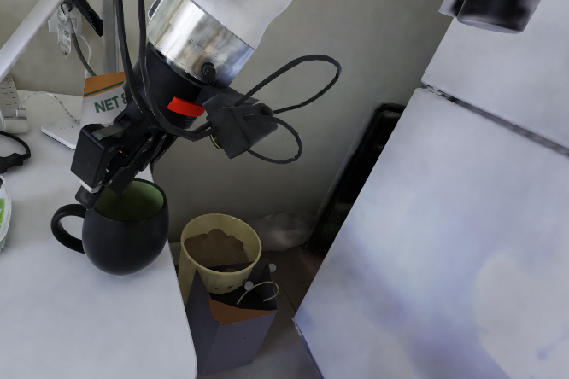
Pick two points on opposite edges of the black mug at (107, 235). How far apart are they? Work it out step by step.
Real size ≈ 13.6 cm
Endpoints: (73, 250), (168, 210)
Apparent size = √((168 − 73)² + (250 − 210)²) = 103 px
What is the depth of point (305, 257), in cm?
161.7
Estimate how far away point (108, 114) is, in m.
0.547
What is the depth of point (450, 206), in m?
0.680
